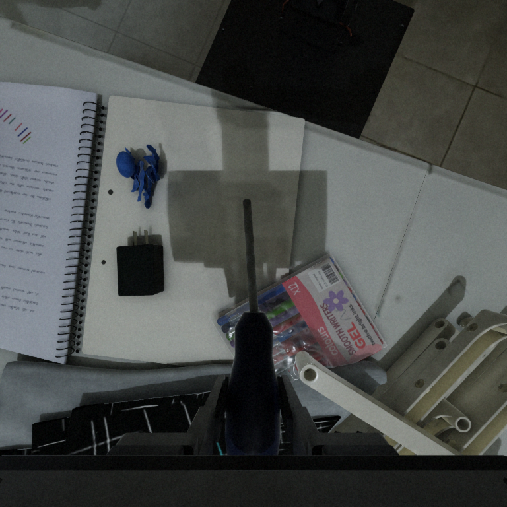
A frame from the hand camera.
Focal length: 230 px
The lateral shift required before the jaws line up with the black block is 12.6 centimeters to the left.
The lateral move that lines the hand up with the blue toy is 12.4 centimeters to the left.
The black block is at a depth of 23.6 centimeters.
